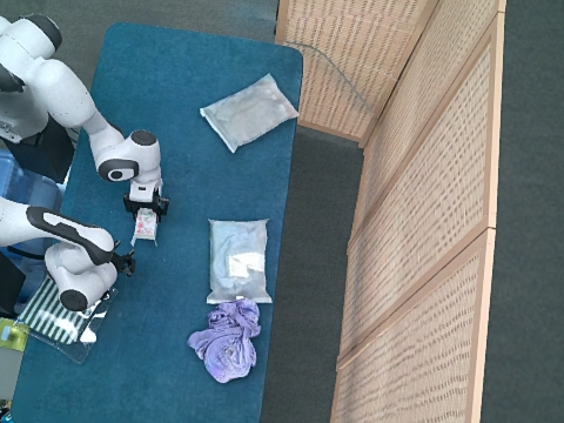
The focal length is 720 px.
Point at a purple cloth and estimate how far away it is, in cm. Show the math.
Position in the image: (222, 353)
Edge pixels: (212, 311), (254, 367)
Span in the image = √((254 − 212)² + (367 − 311)²) = 70 px
Physical span ≈ 21.3 cm
Distance from the camera = focal length × physical span / span in the image = 720 × 21.3 / 70 = 219.1 cm
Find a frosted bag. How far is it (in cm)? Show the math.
Position in the image: (247, 272)
Edge pixels: (210, 260), (264, 260)
Span in the image = 264 − 210 = 54 px
Physical span ≈ 16.7 cm
Distance from the camera = focal length × physical span / span in the image = 720 × 16.7 / 54 = 222.7 cm
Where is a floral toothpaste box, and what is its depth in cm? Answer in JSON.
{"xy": [143, 220], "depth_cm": 219.3}
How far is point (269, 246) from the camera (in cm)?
228.1
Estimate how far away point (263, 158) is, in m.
2.384
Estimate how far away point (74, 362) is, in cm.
209.8
